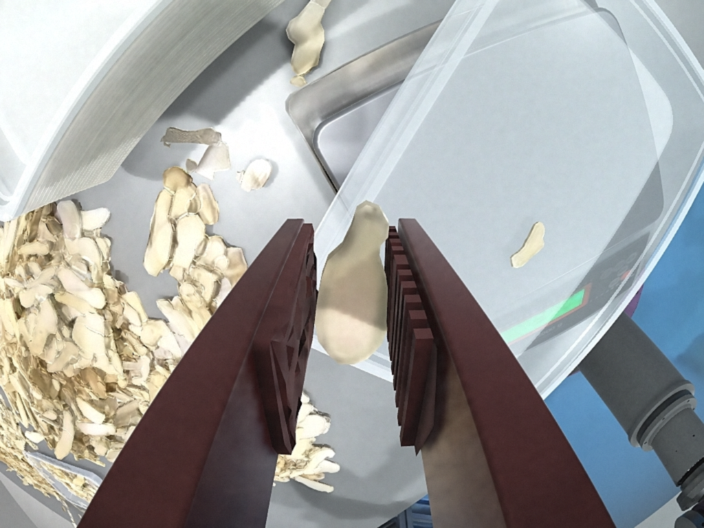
| estimated depth of the mushroom slice @ (356, 335) | 72 mm |
| true distance the mushroom slice @ (356, 335) to the surface at (311, 186) | 186 mm |
| further back: the surface at (669, 466) or the surface at (262, 456) | The surface at (669, 466) |
| camera range to the surface at (315, 317) | 70 mm |
